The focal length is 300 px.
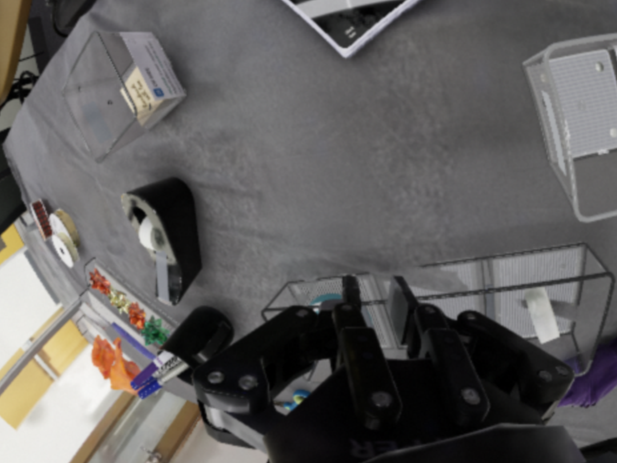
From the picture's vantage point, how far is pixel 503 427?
35 mm

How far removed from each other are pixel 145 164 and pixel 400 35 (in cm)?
30.9

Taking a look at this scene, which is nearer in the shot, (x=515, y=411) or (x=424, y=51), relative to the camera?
(x=515, y=411)

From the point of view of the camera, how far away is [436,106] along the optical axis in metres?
0.201

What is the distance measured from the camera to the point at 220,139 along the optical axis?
0.286 metres

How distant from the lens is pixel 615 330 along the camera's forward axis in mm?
204

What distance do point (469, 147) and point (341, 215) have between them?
129 millimetres

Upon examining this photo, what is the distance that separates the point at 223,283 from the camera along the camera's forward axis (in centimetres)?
39.9

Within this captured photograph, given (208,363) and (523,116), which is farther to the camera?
(523,116)

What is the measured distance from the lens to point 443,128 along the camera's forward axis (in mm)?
206

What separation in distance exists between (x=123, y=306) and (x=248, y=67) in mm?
534

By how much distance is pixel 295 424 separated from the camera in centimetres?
6.5

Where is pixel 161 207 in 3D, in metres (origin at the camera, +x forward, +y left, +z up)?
(0.287, 0.149, 0.027)

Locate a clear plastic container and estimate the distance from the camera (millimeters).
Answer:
(120, 126), 280 millimeters

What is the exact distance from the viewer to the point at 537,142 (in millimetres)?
180

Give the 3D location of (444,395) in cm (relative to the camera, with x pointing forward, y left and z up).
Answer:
(7.1, -3.9, -4.5)

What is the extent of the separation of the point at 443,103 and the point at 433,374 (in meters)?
0.191

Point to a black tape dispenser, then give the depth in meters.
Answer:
[177,274], 0.347 meters

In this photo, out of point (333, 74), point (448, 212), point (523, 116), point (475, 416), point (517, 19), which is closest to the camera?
point (475, 416)
